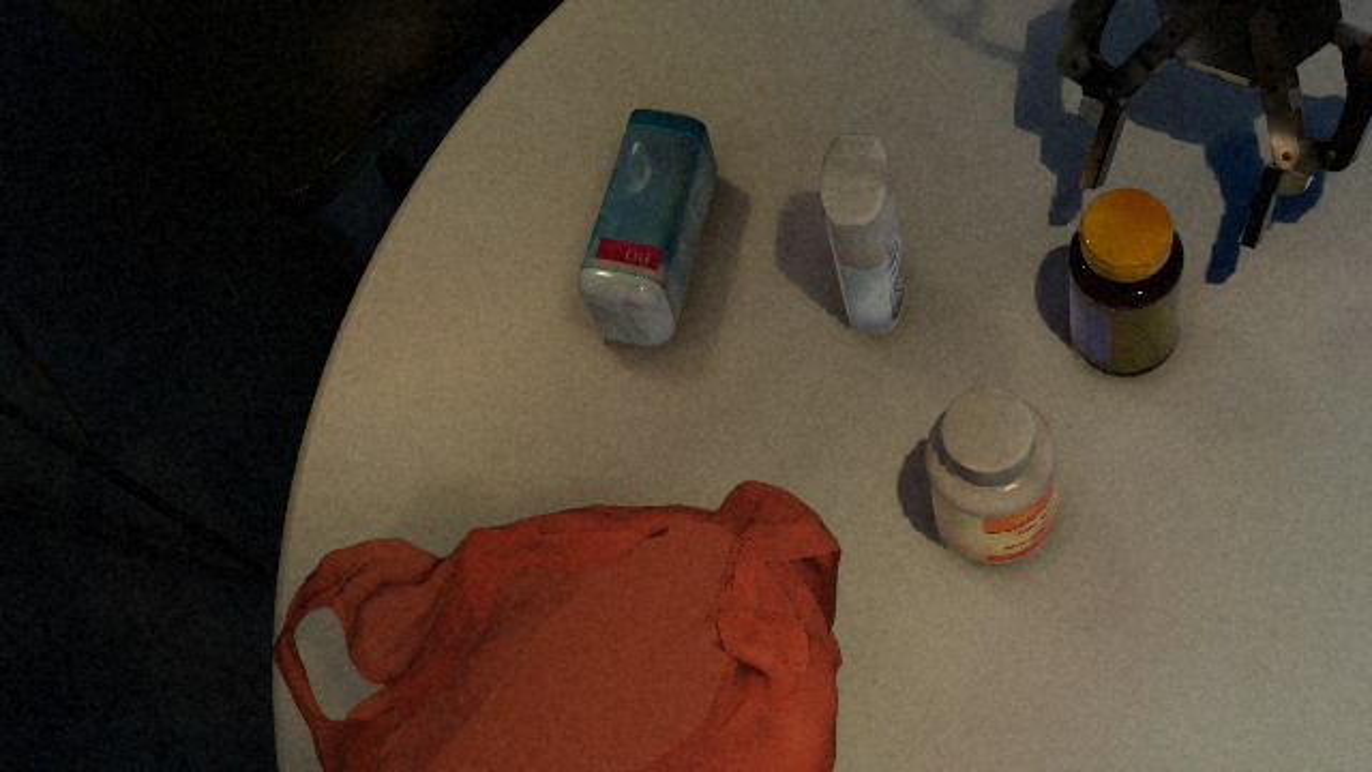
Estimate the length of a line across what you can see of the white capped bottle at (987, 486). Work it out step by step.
Physical span ~ 5.5 cm
Opposite edges: (932, 494), (1056, 478)
Span in pixels = sqrt((1056 - 932)**2 + (494 - 478)**2) = 125 px
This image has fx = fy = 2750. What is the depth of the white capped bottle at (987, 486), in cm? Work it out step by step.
Depth = focal length * physical span / span in pixels = 2750 * 5.5 / 125 = 121.0 cm
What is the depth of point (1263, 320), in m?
1.27
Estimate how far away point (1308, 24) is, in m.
1.17
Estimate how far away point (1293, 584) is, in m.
1.22
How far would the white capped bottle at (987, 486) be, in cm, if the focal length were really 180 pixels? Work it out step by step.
Depth = focal length * physical span / span in pixels = 180 * 5.5 / 125 = 7.9 cm
